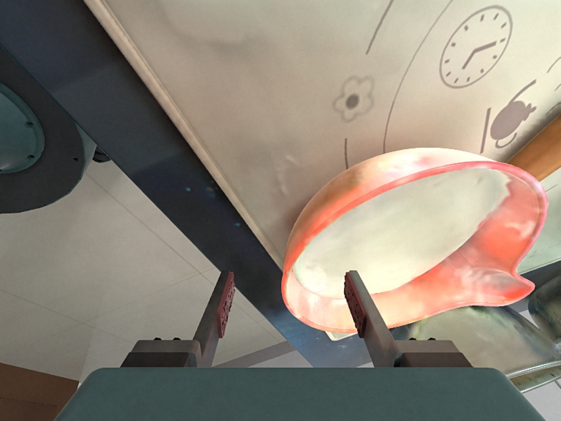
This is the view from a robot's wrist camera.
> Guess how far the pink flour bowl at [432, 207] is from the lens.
about 17.4cm
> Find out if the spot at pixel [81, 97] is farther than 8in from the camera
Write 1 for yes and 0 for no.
0
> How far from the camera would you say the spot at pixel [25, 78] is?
about 53.5cm
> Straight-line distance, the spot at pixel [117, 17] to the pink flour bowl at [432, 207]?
about 19.2cm
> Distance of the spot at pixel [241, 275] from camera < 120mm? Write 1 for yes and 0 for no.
0
